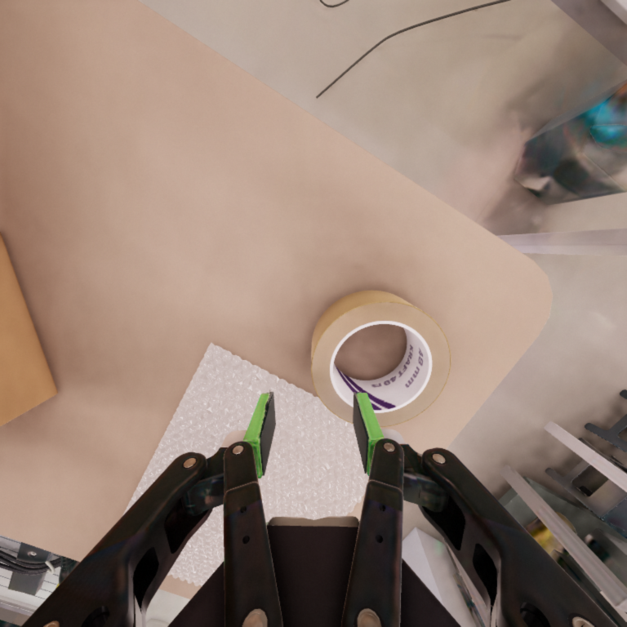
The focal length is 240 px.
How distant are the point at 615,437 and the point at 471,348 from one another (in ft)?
5.763

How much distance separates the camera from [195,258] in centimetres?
21.9

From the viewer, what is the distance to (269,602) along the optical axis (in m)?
0.058

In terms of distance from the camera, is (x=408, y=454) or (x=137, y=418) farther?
(x=137, y=418)

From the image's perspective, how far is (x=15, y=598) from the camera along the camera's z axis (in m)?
0.543

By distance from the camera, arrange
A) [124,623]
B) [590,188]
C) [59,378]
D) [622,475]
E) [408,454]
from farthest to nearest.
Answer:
[622,475]
[590,188]
[59,378]
[408,454]
[124,623]

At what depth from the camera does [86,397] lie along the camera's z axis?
0.848 feet

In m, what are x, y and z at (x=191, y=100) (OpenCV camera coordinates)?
(-0.095, -0.165, 0.188)

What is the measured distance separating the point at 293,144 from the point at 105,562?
0.247 metres

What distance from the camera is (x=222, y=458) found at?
0.109 meters

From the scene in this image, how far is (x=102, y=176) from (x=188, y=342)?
157 millimetres

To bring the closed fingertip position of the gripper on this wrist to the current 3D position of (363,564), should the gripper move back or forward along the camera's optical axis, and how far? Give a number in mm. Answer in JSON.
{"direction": "back", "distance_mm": 91}

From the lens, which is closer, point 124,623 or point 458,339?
point 124,623

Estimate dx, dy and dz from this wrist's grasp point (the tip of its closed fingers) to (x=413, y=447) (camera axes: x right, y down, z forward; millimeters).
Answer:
(114, 94, 120)

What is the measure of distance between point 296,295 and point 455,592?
2.016 metres

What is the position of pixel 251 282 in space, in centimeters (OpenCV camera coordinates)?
(-5.8, -2.9, 22.5)

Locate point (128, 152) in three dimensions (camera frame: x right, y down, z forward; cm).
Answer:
(-15.1, -13.2, 19.7)

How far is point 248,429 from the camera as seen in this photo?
0.395 ft

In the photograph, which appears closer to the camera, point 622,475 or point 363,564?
point 363,564

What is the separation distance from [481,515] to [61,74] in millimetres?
363

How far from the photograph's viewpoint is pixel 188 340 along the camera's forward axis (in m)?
0.241

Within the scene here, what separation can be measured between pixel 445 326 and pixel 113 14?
0.361m

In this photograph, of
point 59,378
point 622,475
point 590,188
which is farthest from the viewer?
point 622,475

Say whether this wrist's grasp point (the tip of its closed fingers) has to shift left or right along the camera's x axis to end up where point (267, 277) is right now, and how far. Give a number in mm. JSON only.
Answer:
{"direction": "left", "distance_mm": 43}

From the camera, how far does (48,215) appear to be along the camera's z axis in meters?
0.210

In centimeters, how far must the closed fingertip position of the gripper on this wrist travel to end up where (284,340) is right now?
9.6

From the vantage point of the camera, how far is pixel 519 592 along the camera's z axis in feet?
0.198
